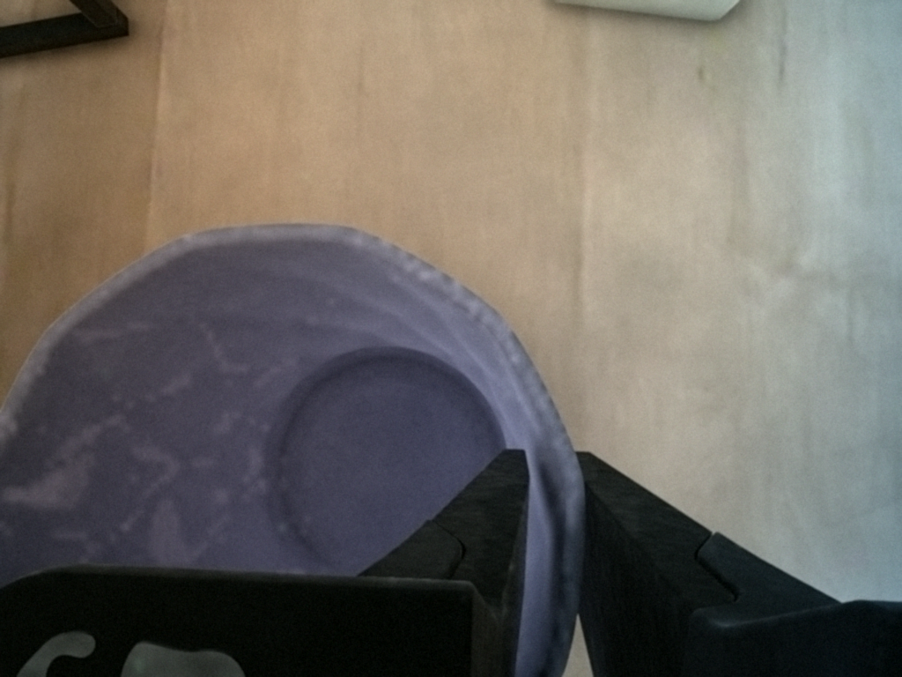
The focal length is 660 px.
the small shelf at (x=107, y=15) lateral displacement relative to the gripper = Left 5.3 inches
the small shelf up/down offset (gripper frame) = Up 3.6 inches
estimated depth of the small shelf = 8.4 inches
